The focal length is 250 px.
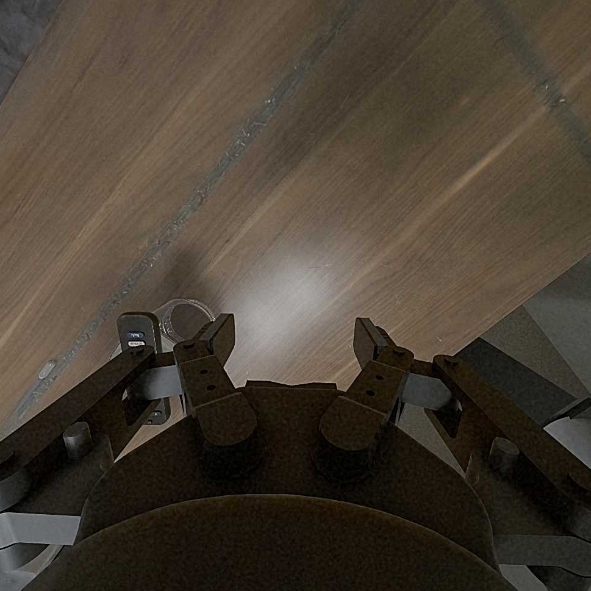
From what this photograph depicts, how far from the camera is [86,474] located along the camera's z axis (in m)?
0.061

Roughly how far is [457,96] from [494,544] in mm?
453

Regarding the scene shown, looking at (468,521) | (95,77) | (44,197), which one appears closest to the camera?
(468,521)

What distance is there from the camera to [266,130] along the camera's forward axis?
0.342 meters

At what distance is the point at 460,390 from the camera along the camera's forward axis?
8.5cm

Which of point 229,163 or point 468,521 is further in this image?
point 229,163

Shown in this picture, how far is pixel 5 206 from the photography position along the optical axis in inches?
14.66

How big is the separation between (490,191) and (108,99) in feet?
1.788

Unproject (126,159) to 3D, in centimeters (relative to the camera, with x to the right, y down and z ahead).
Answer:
(-24.1, -19.5, 35.3)

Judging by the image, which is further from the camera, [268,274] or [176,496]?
[268,274]

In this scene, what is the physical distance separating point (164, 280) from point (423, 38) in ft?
1.594

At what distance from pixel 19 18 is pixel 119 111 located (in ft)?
0.414

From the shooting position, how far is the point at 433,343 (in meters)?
0.430

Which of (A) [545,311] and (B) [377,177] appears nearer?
(B) [377,177]

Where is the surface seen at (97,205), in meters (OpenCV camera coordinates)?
(-0.296, -0.135, 0.371)

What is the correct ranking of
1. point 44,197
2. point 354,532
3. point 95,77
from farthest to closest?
1. point 44,197
2. point 95,77
3. point 354,532

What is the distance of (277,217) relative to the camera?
374mm

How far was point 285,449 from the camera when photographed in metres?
0.062

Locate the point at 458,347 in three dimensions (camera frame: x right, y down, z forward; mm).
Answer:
(278, 87, 433)

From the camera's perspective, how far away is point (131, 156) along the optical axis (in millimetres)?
352

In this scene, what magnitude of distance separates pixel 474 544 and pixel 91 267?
509 mm

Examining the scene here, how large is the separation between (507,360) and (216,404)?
0.758m

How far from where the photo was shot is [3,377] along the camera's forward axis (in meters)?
0.457
